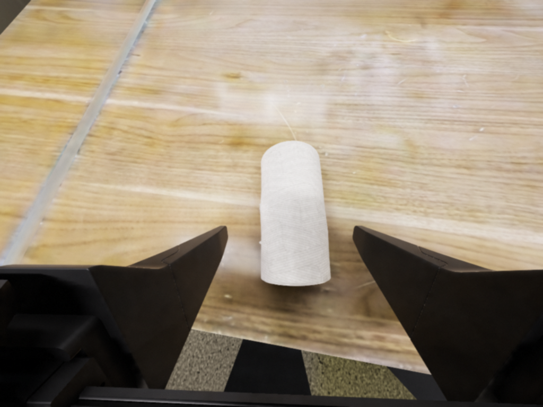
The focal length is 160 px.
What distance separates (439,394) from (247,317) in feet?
2.098

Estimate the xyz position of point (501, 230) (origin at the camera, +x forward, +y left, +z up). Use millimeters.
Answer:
(140, -204, -24)

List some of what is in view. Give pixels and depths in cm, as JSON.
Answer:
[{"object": "white string spool", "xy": [304, 221], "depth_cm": 9.8}]

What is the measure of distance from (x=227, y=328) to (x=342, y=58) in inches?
12.78

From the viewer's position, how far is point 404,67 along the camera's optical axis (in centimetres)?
19.5

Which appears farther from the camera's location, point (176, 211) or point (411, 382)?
point (411, 382)

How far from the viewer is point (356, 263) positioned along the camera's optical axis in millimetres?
137

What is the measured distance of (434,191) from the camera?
151 mm

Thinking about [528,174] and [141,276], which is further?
[528,174]

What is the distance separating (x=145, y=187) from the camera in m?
0.163

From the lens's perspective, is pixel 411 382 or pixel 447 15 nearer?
pixel 447 15

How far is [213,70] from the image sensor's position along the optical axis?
20.5 centimetres

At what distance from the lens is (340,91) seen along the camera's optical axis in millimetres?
188

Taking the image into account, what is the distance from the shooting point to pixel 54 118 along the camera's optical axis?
19.3cm

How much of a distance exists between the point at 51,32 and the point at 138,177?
31.1cm

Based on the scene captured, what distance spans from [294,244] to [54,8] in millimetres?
525

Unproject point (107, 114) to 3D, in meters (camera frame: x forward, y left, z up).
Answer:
(0.191, 0.200, 0.109)

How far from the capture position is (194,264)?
2.85 inches
